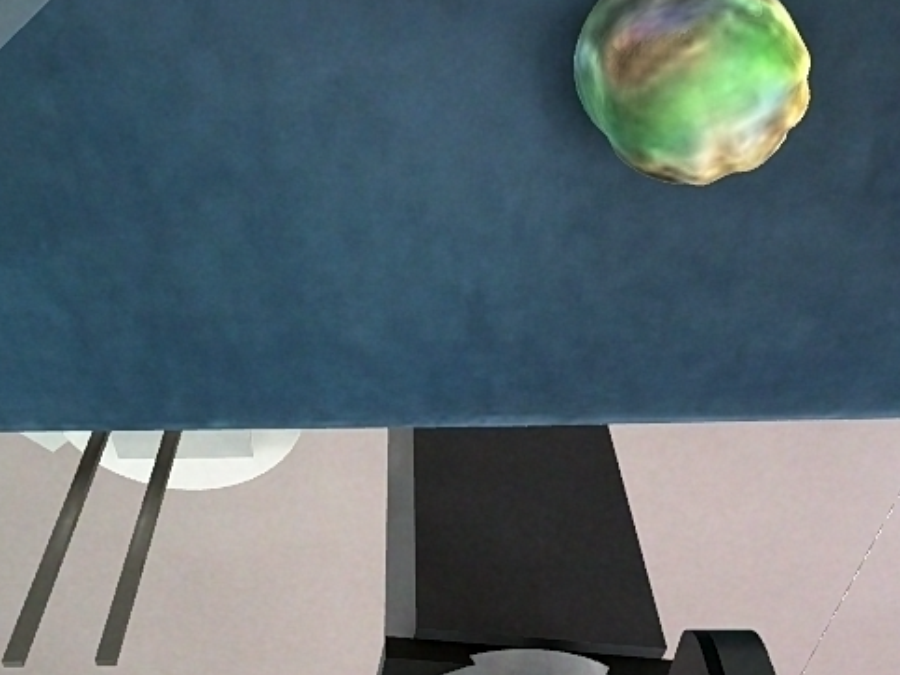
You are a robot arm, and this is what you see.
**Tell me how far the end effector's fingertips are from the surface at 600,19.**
21.2 centimetres

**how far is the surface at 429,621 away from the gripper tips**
39.0 centimetres

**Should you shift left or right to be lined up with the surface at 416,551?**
right

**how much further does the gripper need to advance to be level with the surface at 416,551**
27.1 centimetres

